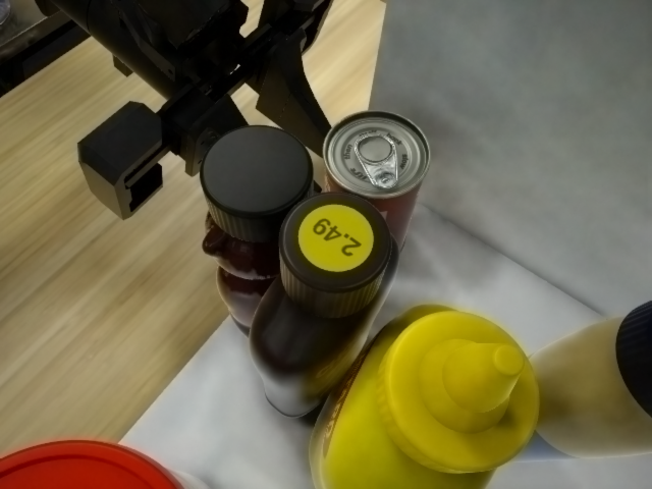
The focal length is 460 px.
The camera sees point <145, 487> at a depth of 14.2 cm.
The distance from point <644, 46> to point <416, 349> is 14.4 cm.
Seen from the camera, point <585, 396> lies at a depth of 14.0 cm.
Subtracting the depth of point <416, 349> from that of point <12, 169> gives 24.6 cm.
The camera's distance to point <644, 46> comes out to 16.8 cm.
The camera's distance to point <491, 192> comes out to 27.2 cm.
